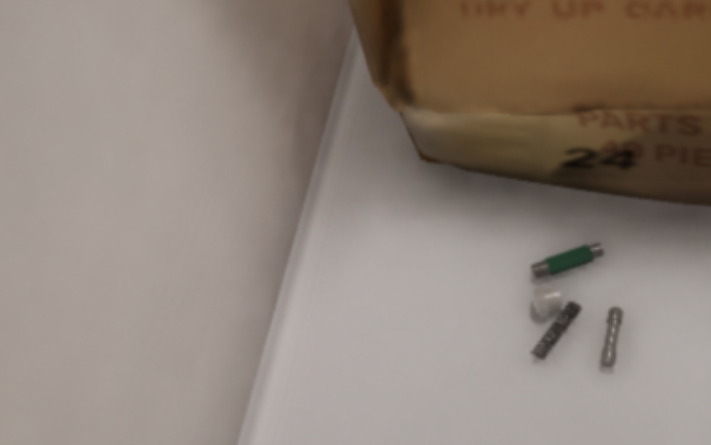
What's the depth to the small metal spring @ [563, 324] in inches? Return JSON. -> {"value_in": 9}
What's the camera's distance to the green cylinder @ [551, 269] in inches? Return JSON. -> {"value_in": 10}
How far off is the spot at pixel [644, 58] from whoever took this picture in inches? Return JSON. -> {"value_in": 8}
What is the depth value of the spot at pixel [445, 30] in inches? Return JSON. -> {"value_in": 9}
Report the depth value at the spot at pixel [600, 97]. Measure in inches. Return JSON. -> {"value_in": 9}
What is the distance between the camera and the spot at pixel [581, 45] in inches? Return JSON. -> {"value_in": 9}
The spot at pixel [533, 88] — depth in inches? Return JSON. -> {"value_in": 9}
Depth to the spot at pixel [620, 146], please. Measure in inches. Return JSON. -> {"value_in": 9}
